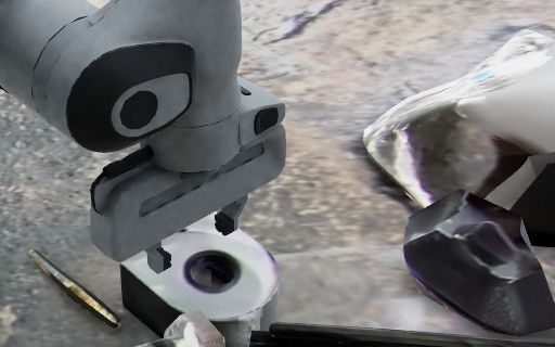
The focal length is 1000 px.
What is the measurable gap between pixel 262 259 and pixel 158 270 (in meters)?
0.17

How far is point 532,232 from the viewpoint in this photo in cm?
120.5

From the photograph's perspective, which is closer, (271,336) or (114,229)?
(114,229)

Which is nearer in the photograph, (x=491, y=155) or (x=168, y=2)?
(x=168, y=2)

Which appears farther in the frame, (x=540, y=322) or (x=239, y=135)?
(x=540, y=322)

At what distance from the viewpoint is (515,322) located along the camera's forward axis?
106.3 cm

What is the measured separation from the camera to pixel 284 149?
3.070ft

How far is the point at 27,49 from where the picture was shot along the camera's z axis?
74.4cm

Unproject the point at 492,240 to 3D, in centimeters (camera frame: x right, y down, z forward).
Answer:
(23.2, 7.2, 108.3)

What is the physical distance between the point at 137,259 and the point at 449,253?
335 millimetres

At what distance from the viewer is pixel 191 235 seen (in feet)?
3.53

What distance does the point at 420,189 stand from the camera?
1.26 m

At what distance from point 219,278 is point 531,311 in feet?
1.10

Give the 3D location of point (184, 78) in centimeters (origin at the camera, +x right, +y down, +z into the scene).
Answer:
(-6.9, -7.1, 75.2)

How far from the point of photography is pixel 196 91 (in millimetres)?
778

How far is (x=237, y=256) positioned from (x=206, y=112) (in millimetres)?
282

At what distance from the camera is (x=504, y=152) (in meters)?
1.30

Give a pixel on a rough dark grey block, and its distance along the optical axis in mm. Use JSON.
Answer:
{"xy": [495, 281], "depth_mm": 1049}
